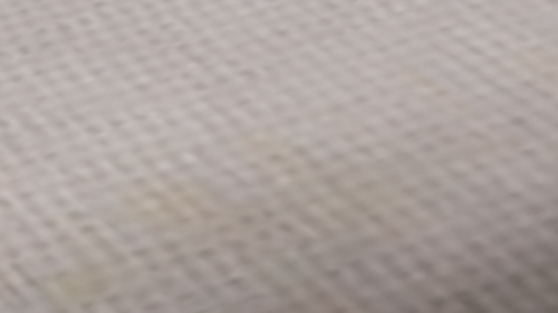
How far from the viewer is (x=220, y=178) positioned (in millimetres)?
797

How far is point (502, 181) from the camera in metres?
0.770

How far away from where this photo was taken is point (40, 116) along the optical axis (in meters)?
0.855

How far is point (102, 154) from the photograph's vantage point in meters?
0.823

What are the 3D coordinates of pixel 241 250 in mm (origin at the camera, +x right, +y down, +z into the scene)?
(-10, 26, 751)

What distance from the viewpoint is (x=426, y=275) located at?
723mm

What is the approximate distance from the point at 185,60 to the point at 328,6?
0.058 metres

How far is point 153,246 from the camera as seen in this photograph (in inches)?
29.94

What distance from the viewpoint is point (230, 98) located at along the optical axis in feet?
2.787

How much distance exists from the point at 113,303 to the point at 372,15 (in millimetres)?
202

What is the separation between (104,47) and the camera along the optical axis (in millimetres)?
902

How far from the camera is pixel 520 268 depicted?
720 millimetres

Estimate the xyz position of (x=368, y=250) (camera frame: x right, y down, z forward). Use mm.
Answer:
(25, 26, 741)

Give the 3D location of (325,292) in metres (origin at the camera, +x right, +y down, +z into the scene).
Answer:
(0.012, 0.036, 0.722)
